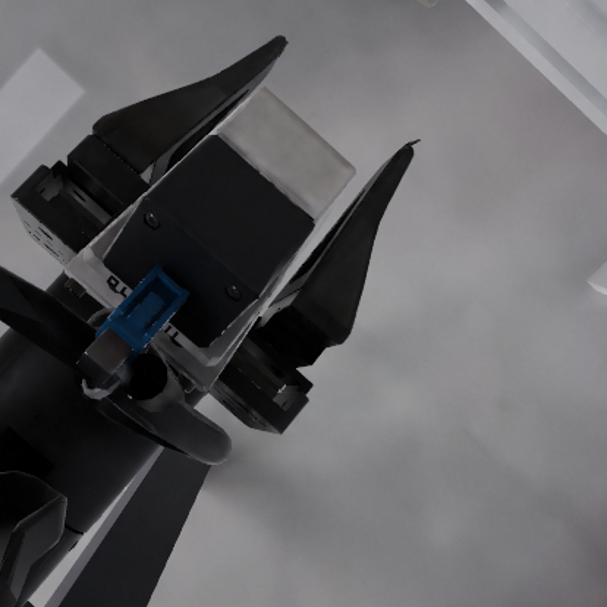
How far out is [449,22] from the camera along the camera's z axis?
0.968 meters

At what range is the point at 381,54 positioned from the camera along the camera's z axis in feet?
3.200

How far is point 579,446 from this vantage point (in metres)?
1.019

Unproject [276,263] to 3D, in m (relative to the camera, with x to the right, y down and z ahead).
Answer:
(-0.005, -0.008, 0.185)

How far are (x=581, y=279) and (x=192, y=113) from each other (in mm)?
794

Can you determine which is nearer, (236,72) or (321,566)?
(236,72)

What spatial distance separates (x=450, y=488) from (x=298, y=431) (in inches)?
6.98

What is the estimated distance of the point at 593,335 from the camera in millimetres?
1003

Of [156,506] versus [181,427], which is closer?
[181,427]

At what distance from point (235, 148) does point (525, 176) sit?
2.749 feet

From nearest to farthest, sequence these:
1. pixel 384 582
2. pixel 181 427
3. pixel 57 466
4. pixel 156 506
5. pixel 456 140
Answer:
pixel 181 427 → pixel 57 466 → pixel 156 506 → pixel 456 140 → pixel 384 582

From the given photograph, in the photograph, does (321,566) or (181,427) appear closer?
(181,427)

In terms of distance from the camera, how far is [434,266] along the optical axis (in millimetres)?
1001

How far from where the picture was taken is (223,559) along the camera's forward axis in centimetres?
105.0

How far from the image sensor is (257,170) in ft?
0.635

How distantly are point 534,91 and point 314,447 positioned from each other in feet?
1.476

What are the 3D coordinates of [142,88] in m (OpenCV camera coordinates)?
(-0.172, -0.230, 0.990)

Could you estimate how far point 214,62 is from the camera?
983 mm

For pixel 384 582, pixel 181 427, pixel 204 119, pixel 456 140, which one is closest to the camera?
pixel 181 427

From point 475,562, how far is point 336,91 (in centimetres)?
53.3

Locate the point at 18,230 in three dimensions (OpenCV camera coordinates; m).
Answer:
(-0.309, -0.079, 1.014)

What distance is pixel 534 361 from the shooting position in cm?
101.0

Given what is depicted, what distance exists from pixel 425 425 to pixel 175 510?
0.324 meters
